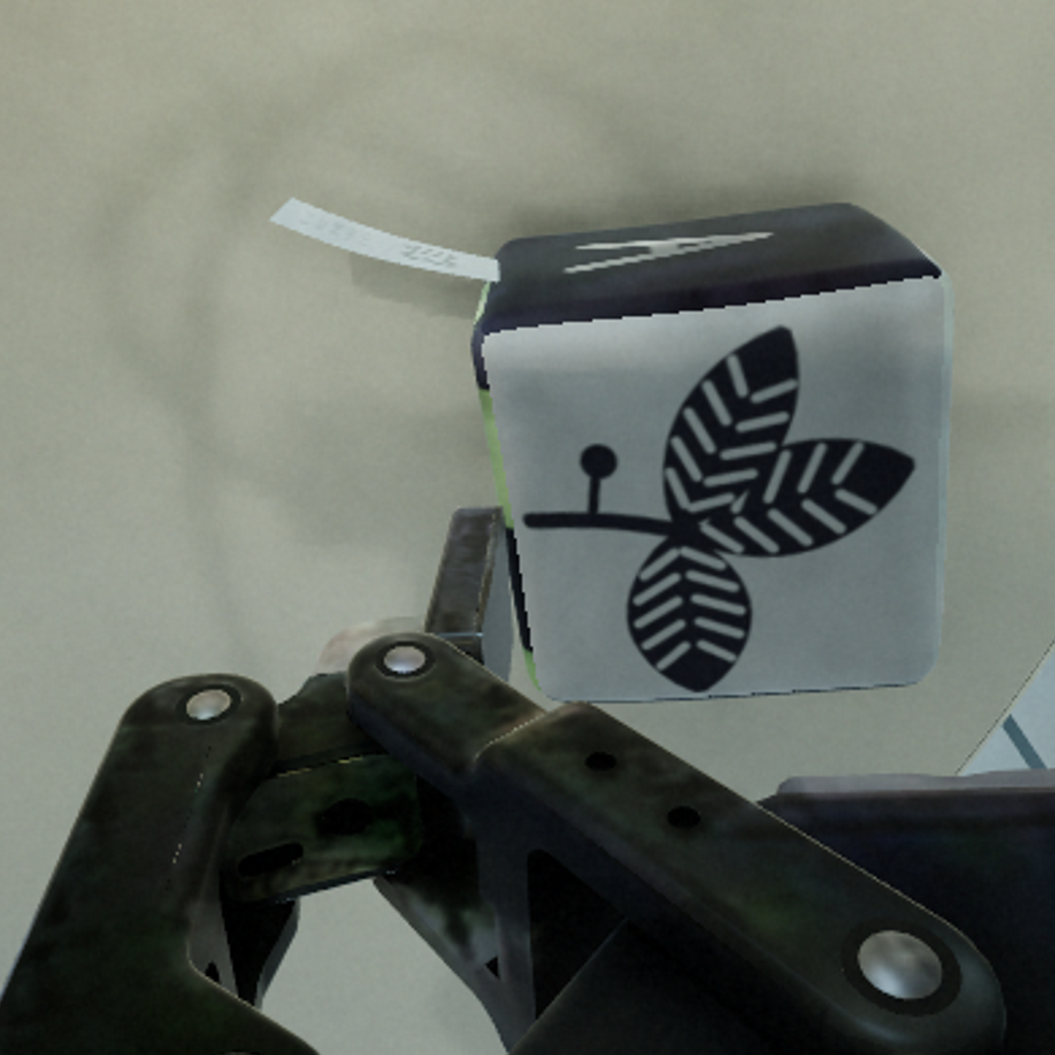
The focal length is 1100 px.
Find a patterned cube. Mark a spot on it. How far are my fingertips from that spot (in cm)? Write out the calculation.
Where the fingertips would meet: at (798, 524), depth ≈ 16.9 cm
Patterned cube: at (645, 474), depth ≈ 18.7 cm
Forward = object depth − fingertip depth = 18.7 − 16.9 = 1.8 cm
Right of the fingertips ≈ -2.2 cm
Down from the fingertips ≈ -0.6 cm
Distance = √(forward² + right² + down²) = √(1.8² + (-2.2)² + (-0.6)²) = 2.9 cm
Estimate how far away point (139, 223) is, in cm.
25.3
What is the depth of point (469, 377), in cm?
26.6
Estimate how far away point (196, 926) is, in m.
0.082
